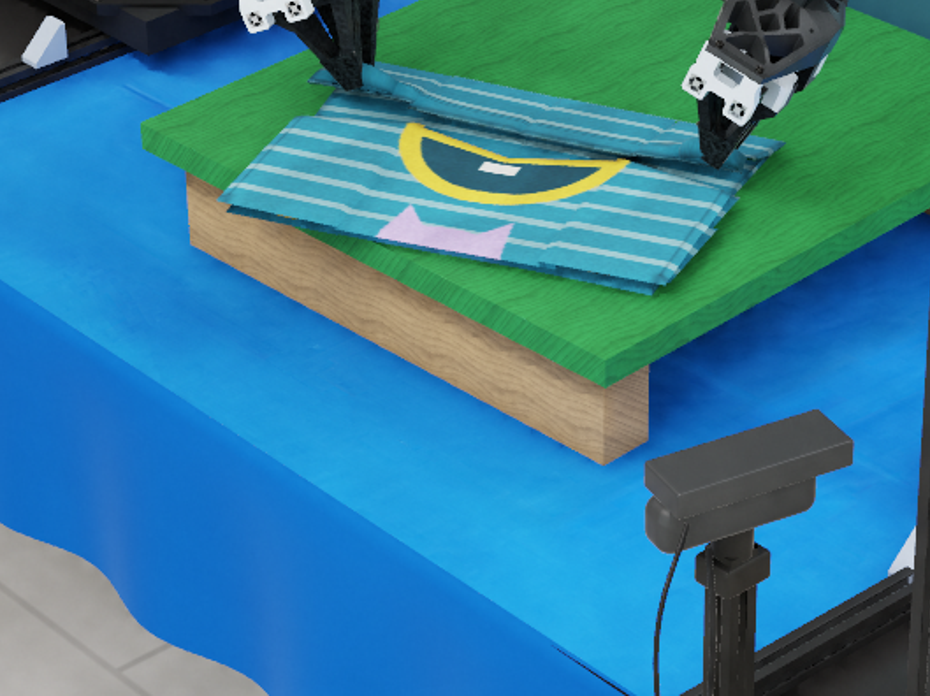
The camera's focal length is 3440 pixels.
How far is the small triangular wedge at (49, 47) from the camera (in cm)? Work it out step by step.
Actual span ≈ 3.9 cm
Edge pixels: (36, 68), (64, 23)
Apparent span = √((64 − 36)² + (68 − 23)²) = 53 px
Depth = focal length × actual span ÷ apparent span = 3440 × 3.9 ÷ 53 = 253.1 cm
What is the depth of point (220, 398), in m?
2.18
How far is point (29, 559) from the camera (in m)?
3.30
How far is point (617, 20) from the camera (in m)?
2.42
